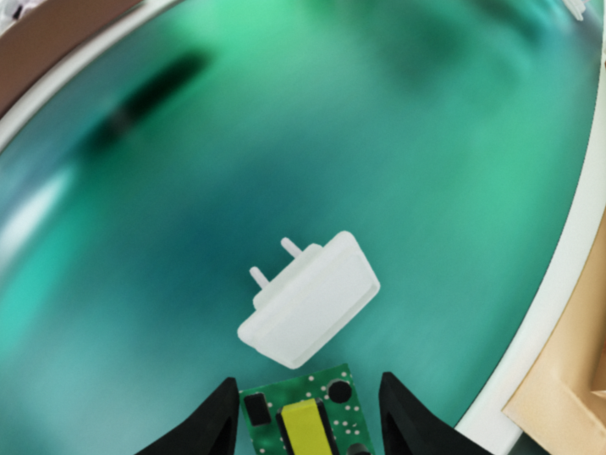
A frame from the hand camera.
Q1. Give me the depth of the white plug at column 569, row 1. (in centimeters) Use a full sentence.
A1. Looking through the camera, the white plug at column 569, row 1 is about 25 cm away.

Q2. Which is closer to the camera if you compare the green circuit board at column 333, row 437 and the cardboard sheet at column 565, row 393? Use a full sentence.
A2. Between the green circuit board at column 333, row 437 and the cardboard sheet at column 565, row 393, the one closer to the camera is the green circuit board.

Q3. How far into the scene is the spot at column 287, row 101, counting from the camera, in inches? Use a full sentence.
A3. The spot at column 287, row 101 is at a depth of 8 in.

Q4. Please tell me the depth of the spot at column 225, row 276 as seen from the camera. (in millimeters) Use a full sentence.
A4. From the viewpoint of this photo, the spot at column 225, row 276 is 154 mm away.

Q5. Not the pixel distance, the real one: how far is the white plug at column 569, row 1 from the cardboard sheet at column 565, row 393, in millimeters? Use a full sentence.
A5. The distance from the white plug at column 569, row 1 to the cardboard sheet at column 565, row 393 is 490 mm.

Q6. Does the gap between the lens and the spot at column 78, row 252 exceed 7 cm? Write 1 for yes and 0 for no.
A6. 1

